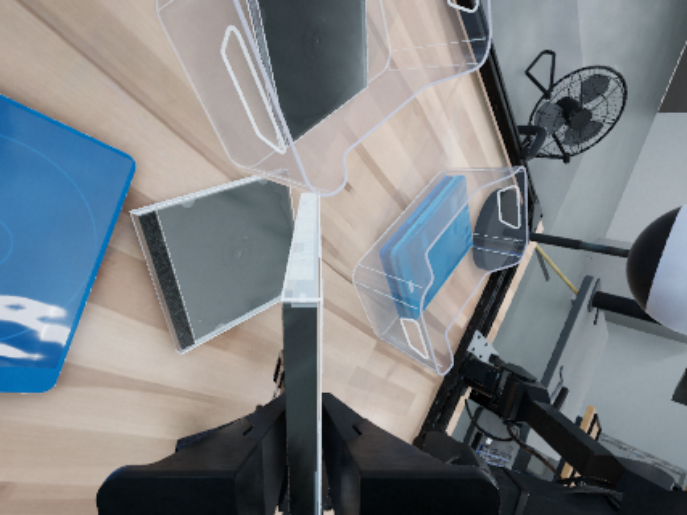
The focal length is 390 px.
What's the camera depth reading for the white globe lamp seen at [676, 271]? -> approx. 20.8 in
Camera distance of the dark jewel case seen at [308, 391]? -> approx. 4.2 in
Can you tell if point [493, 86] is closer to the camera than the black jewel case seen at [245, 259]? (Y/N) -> N
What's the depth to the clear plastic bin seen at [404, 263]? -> approx. 17.8 in
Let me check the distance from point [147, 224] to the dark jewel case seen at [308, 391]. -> approx. 8.9 in
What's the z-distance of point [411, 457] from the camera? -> approx. 3.4 in
